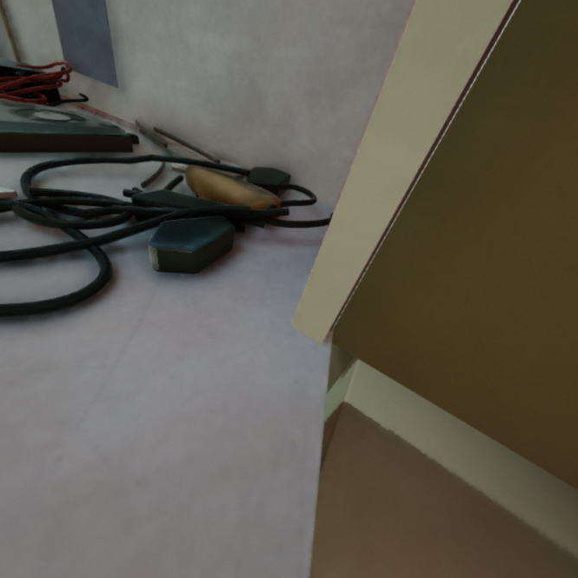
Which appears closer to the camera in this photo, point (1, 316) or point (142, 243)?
point (1, 316)

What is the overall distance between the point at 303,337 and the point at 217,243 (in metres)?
0.058

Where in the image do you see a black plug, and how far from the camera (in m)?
[202,237], 0.101 m

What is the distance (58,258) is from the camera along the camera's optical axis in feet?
0.294

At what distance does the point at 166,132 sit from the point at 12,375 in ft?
0.937

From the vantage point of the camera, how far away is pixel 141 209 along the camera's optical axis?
0.111m

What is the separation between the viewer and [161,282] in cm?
9.5

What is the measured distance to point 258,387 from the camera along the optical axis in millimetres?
75

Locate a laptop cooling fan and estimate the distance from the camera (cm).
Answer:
(3,127), 13.7 cm

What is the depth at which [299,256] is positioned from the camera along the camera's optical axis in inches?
5.39

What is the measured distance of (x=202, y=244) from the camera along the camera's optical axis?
97 millimetres

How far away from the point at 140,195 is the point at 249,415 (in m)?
0.118

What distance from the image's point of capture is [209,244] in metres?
0.100

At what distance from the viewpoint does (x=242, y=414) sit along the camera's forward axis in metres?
0.068

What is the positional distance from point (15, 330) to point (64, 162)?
0.443 ft

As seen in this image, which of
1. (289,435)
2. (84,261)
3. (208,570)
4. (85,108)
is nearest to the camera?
(208,570)

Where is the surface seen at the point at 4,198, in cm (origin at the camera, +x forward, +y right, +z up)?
(10.8, -14.9, 4.7)

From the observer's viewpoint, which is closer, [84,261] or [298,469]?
[298,469]

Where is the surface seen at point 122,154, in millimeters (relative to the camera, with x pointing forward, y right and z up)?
(190, -151, 121)

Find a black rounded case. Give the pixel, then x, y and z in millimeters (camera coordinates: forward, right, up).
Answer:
(4, 74), at (219, -315, 237)
